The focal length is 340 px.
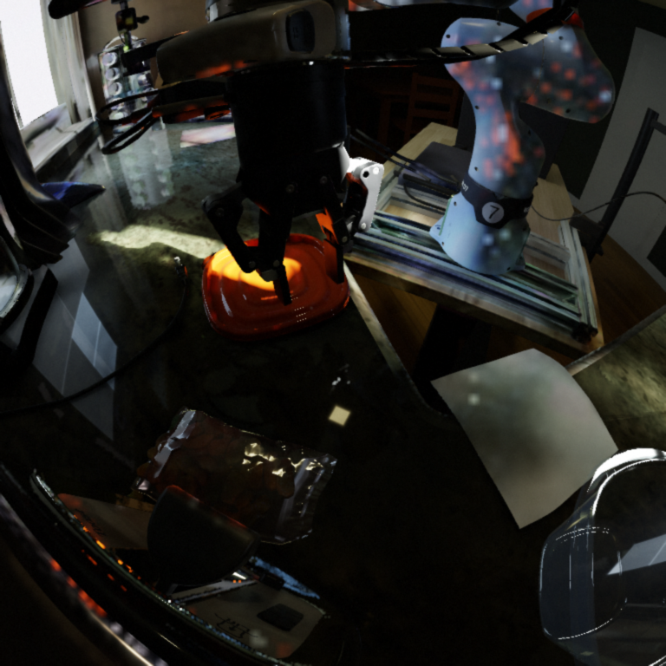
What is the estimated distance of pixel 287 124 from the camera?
0.540ft

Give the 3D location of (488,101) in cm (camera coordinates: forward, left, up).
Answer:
(33.3, -20.3, 30.1)

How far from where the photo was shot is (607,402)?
27.7 centimetres

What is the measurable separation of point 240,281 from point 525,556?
0.385 meters

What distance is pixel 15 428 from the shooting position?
0.229 metres

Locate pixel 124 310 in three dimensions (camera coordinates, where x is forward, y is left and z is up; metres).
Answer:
(0.339, 0.242, 0.027)

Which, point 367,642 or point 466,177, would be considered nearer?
point 367,642

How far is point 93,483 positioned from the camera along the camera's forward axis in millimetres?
213

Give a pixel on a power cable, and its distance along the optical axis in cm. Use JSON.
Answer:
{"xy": [183, 276], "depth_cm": 35.6}

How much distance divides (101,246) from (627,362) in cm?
76.0

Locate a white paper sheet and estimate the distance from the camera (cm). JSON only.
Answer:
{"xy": [546, 442], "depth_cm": 25.0}

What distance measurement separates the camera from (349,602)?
17.6 cm

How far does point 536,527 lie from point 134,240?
0.589 m

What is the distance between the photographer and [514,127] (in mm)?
341

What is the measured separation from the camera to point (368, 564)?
19.5 centimetres

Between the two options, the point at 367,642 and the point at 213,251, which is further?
the point at 213,251

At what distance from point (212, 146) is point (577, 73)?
75.3 centimetres

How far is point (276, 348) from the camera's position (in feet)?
1.027

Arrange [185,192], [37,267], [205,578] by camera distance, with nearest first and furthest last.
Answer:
1. [205,578]
2. [37,267]
3. [185,192]
